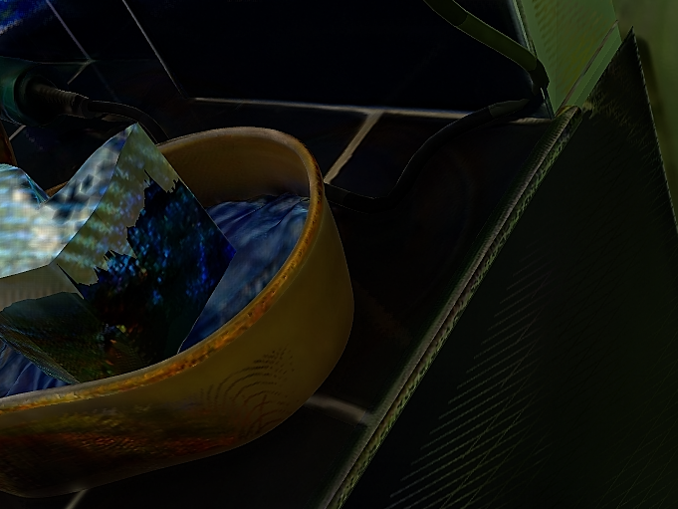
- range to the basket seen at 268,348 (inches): 10.2
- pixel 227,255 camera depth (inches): 11.6
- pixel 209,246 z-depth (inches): 11.3
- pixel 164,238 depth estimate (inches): 10.7
